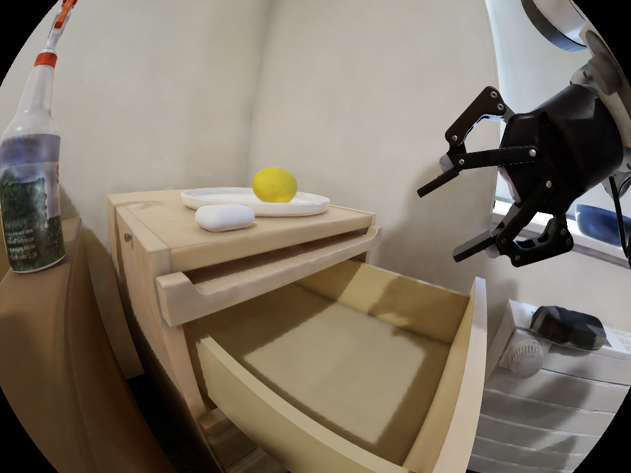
Of the pair the yellow lemon at (275, 186) and the surface at (198, 183), the one farther out is the surface at (198, 183).
Of the pair the white spray bottle at (46, 194) and the surface at (432, 229), the one farther out is the surface at (432, 229).
Of the pair the surface at (147, 169) and the surface at (148, 239), the one farther out is the surface at (147, 169).
Of the pair the surface at (559, 271) and the surface at (166, 179), the one farther out is the surface at (166, 179).
From the lens, the surface at (439, 351) is about 0.330 m away.
In the real scene, the surface at (439, 351) and the yellow lemon at (275, 186) are separated by 0.372 m, point to point.
Between the surface at (432, 229) and the white spray bottle at (46, 194), the distance is 0.644 m.
The surface at (147, 169) and the surface at (166, 179) are 0.071 m apart.
